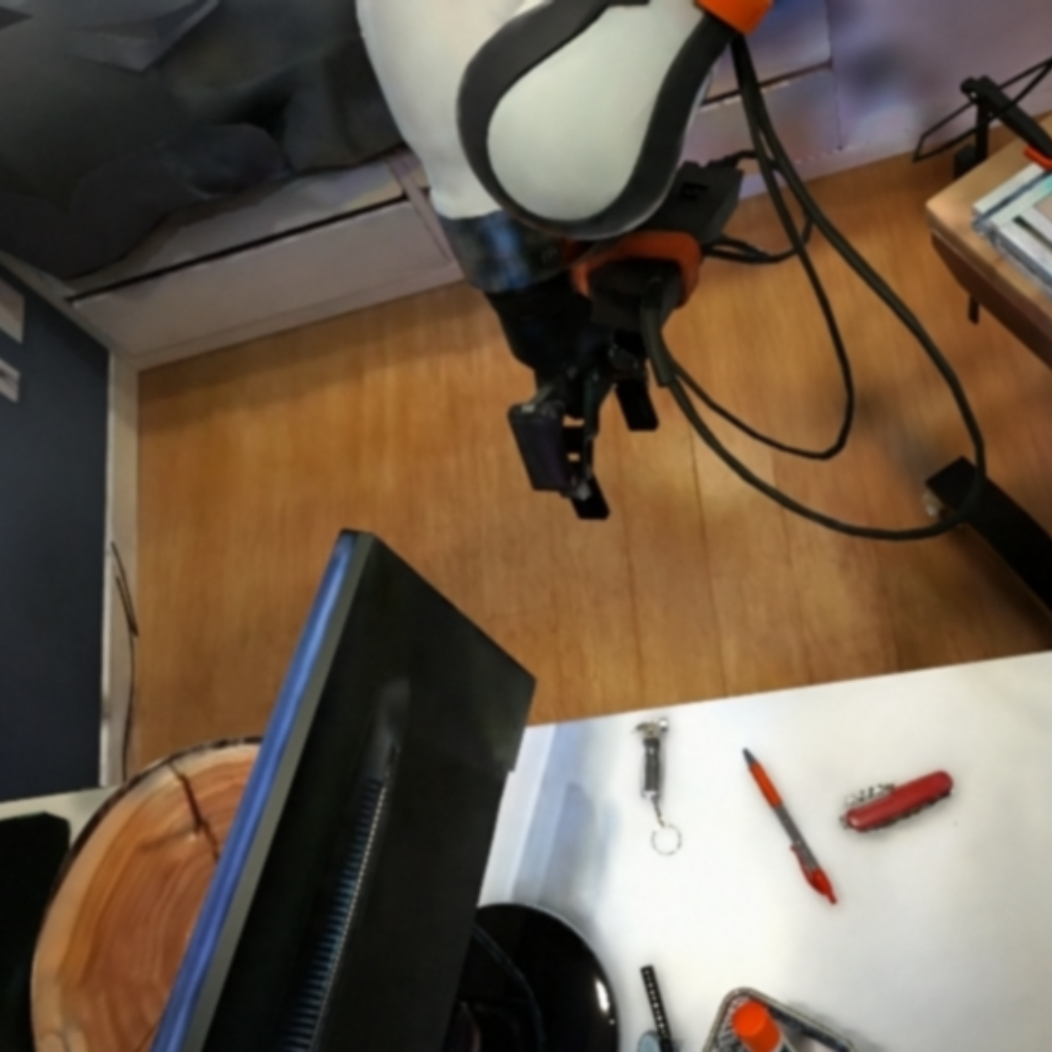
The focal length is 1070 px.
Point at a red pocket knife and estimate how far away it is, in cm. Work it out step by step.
Pixel: (924, 785)
Opposite edges: (839, 821), (953, 783)
Size in pixels = sqrt((953 - 839)^2 + (821 - 783)^2) = 120 px
Physical size ≈ 9.5 cm
Distance = focal length * physical size / size in pixels = 1070 * 9.5 / 120 = 84.7 cm
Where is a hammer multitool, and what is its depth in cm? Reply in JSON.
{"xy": [646, 782], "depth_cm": 93.1}
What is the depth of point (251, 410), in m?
2.27
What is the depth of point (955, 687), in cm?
89.9
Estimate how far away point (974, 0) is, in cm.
173.7
